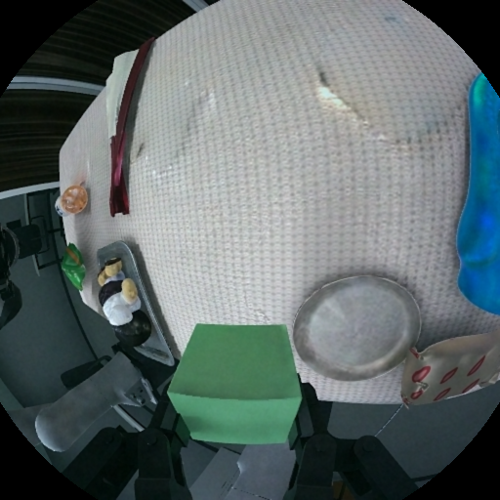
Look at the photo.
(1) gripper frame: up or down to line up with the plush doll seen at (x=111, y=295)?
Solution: down
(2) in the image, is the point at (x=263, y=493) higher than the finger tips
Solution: no
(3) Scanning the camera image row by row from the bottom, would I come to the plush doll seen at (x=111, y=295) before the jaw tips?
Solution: no
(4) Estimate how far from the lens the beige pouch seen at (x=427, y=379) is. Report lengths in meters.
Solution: 0.109 m
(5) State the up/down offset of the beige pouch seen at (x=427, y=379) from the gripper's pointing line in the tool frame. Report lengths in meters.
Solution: 0.053 m down
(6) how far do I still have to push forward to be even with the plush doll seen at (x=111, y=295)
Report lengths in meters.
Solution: 0.201 m
